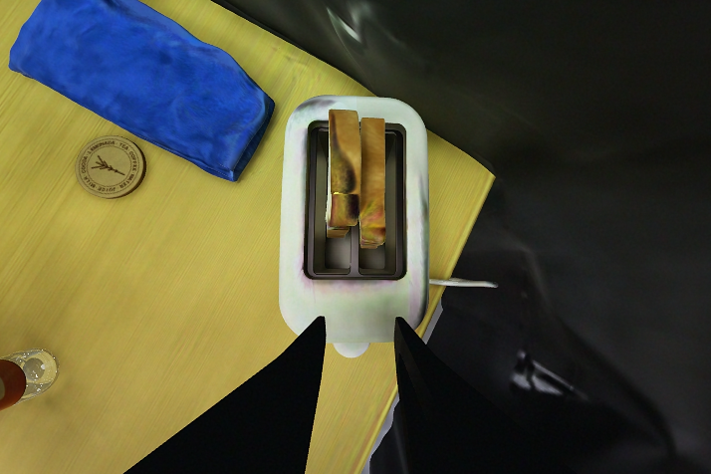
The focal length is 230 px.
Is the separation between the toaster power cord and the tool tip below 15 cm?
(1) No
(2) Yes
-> 1
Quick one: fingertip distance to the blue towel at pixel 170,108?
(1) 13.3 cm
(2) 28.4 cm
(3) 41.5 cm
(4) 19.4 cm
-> 3
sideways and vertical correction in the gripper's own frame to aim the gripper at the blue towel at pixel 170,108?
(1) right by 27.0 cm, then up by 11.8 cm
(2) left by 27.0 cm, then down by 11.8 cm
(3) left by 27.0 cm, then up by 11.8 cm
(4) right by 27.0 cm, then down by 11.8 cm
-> 3
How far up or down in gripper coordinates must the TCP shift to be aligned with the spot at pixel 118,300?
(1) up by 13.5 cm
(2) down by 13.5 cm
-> 2
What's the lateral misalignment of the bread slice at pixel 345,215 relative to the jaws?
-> Left by 1.2 cm
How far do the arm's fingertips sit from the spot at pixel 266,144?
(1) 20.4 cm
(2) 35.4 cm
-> 2
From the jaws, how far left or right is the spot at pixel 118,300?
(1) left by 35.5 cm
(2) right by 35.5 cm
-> 1
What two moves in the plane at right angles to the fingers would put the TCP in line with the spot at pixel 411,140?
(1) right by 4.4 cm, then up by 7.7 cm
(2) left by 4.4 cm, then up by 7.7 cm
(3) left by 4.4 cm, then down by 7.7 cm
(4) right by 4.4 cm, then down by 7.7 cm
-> 1
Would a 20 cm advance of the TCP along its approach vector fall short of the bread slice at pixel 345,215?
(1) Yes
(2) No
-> 2
